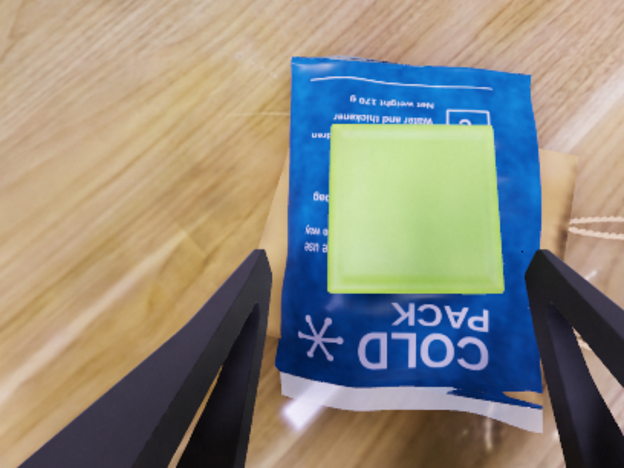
Query: Which is further off, the brown paper bag at x=552, y=161 or the green cube at x=403, y=195?
Options: the brown paper bag | the green cube
Result: the brown paper bag
Query: Estimate depth: point x=604, y=347.
Options: 42 mm | 25 mm | 71 mm | 15 mm
Result: 71 mm
Query: The brown paper bag at x=552, y=161 from point x=413, y=288, distance?
Options: 73 mm | 118 mm
Result: 118 mm
Query: depth from camera for point x=418, y=84
Options: 45 mm | 87 mm | 170 mm | 331 mm
Result: 170 mm
Query: Estimate how far point x=418, y=84 lies from the green cube at x=403, y=195 in the physical scene.
Options: 45 mm | 90 mm
Result: 90 mm
